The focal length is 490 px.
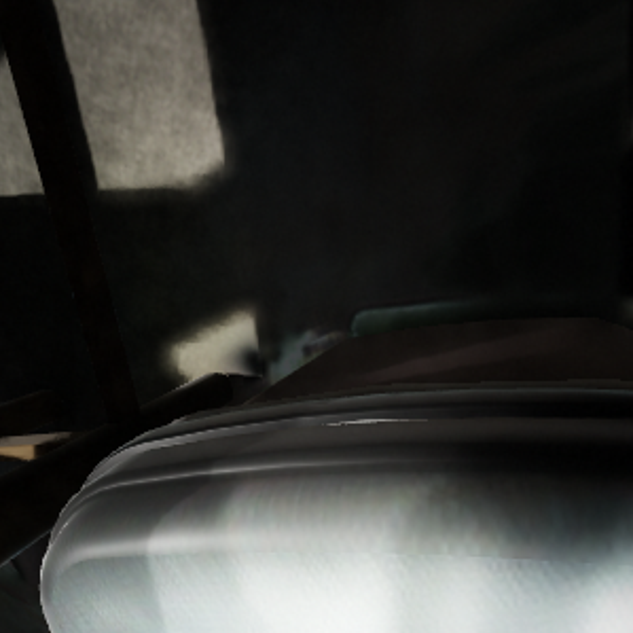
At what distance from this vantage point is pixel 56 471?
24.4 centimetres

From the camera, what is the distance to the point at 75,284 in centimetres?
31.1

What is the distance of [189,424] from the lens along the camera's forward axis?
154 millimetres

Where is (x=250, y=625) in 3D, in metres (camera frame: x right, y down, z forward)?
(-0.016, 0.076, 0.106)

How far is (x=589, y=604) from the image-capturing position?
0.282 ft

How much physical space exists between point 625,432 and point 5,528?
239 millimetres

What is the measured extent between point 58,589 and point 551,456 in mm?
128

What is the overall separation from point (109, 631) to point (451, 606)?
91 mm

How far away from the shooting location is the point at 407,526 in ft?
0.311

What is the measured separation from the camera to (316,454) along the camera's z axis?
0.373 ft

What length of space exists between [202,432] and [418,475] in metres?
0.070

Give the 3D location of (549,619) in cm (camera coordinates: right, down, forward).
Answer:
(4.7, 6.2, 8.8)

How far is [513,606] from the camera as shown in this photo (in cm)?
9.0

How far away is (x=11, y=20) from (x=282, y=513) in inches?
12.33

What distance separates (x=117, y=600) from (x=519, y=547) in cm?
9.9

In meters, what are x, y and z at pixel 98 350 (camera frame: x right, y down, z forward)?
(-0.138, 0.030, 0.314)

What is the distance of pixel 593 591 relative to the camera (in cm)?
8.5

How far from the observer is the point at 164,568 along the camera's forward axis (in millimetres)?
110
